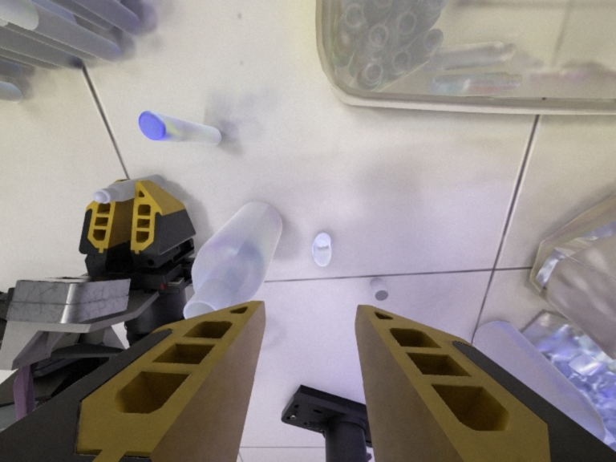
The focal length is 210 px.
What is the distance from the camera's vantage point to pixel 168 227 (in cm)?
19.4

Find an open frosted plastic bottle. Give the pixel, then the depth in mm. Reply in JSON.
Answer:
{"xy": [214, 274], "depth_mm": 132}

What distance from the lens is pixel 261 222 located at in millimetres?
187

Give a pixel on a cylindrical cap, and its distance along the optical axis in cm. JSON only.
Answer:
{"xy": [380, 289], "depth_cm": 24.3}

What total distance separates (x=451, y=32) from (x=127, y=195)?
0.29 metres

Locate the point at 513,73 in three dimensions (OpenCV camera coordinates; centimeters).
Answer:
(17.1, -13.1, 17.8)

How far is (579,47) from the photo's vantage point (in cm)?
17.0

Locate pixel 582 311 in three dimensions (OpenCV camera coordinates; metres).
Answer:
(0.240, 0.070, 0.187)

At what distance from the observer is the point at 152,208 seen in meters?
0.19

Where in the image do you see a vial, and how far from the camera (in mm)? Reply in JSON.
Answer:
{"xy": [22, 18], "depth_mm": 125}

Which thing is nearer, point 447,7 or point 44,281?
point 44,281

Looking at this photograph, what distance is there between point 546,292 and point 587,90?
0.614ft

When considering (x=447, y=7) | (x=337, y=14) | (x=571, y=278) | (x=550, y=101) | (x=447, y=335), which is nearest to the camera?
(x=447, y=335)

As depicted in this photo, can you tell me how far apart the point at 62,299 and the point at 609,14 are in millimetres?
423

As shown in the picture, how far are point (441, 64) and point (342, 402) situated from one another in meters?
0.45

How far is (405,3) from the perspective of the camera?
12.3 centimetres

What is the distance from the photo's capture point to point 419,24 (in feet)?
0.42

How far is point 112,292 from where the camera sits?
147mm

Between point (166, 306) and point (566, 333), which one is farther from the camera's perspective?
point (566, 333)

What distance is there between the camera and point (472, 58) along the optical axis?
0.16 m
